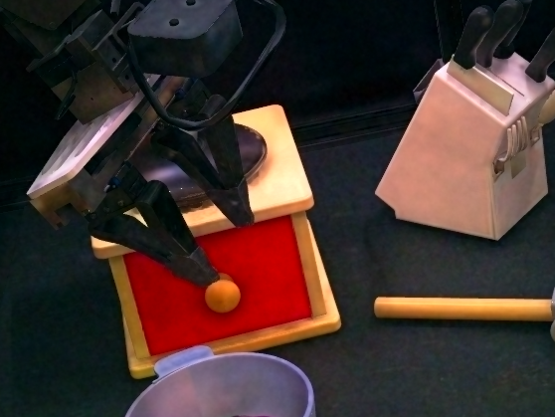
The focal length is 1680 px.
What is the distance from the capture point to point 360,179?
134.7cm

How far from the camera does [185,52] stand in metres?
0.868

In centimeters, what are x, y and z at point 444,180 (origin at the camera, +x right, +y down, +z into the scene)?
(12.1, -2.0, 122.1)

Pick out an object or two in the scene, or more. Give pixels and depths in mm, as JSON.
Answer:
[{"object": "toy spoon", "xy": [544, 115], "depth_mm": 1191}]

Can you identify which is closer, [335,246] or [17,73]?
[335,246]

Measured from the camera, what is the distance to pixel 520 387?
1.074m

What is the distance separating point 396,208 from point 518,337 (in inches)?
7.24

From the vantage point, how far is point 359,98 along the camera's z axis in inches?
55.67

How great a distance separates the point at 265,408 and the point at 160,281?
0.403 ft

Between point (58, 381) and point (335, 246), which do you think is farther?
point (335, 246)

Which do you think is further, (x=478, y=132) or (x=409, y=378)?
(x=478, y=132)

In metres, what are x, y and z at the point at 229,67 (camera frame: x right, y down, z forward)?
(-0.040, -0.117, 1.389)

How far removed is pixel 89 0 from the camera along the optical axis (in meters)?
0.933

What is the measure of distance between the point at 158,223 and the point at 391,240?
36.5cm

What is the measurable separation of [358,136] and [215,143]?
1.402 feet

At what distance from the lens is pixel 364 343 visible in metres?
1.149

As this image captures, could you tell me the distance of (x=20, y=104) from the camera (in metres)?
1.394

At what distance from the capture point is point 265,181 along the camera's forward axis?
3.743ft
